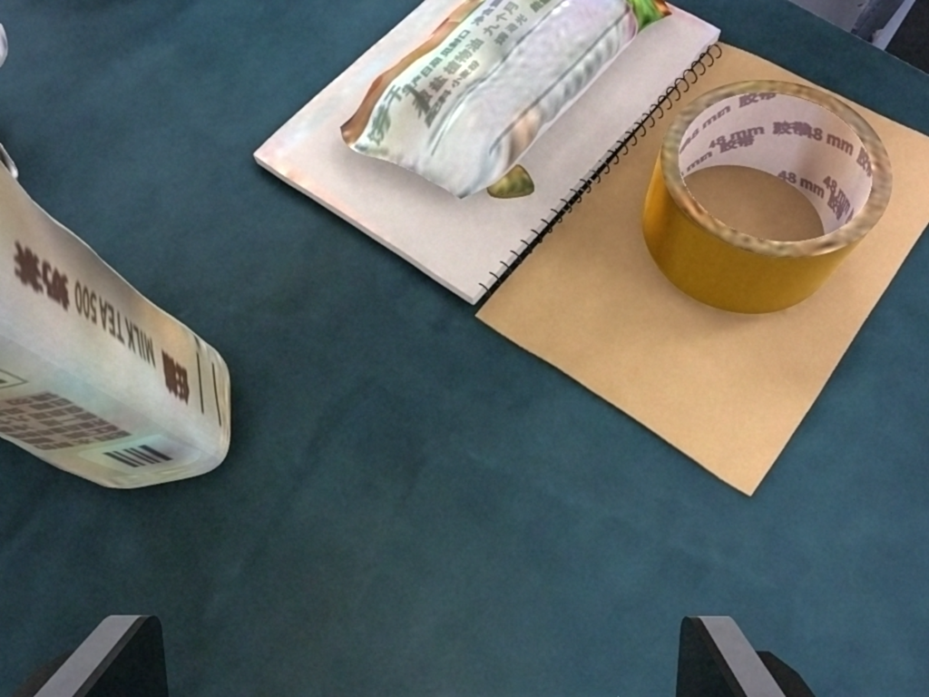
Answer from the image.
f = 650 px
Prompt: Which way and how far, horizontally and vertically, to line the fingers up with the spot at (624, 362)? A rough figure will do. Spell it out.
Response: Right three inches, up zero inches

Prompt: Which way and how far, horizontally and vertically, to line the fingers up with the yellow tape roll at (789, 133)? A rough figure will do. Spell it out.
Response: Right six inches, up four inches

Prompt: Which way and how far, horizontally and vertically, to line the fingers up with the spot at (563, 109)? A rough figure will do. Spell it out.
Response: Right two inches, up five inches

